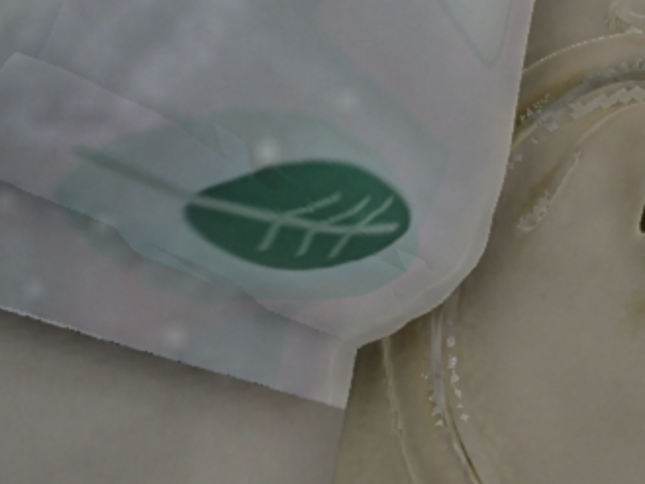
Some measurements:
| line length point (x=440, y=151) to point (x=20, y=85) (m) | 0.08 |
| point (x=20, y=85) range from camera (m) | 0.12 |
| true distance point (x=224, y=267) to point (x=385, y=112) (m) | 0.03 |
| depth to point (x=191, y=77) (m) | 0.12 |
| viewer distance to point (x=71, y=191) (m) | 0.13 |
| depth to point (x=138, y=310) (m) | 0.15 |
